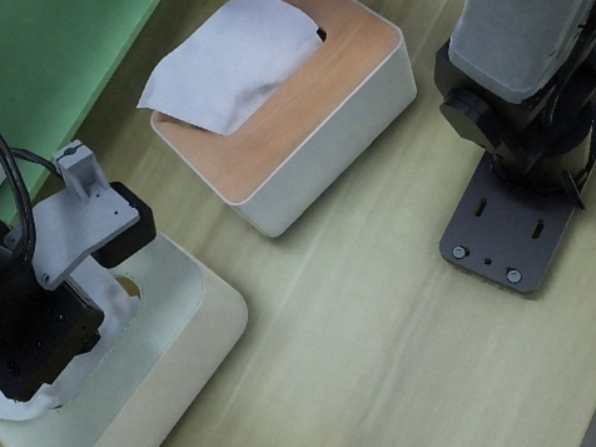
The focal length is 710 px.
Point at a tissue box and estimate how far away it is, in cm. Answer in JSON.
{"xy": [167, 391], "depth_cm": 51.0}
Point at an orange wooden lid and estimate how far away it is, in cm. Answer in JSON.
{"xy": [343, 68], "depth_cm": 52.7}
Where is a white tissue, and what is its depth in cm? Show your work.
Location: (251, 59)
Opposite edges: (177, 117), (289, 4)
Size in pixels = sqrt((289 - 177)^2 + (117 - 4)^2) = 159 px
Real size: about 12.3 cm
Depth = focal length * real size / size in pixels = 710 * 12.3 / 159 = 54.9 cm
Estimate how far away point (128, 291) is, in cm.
52.4
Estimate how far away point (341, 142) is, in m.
0.548
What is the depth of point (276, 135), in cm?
52.5
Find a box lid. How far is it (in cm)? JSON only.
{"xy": [155, 321], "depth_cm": 49.4}
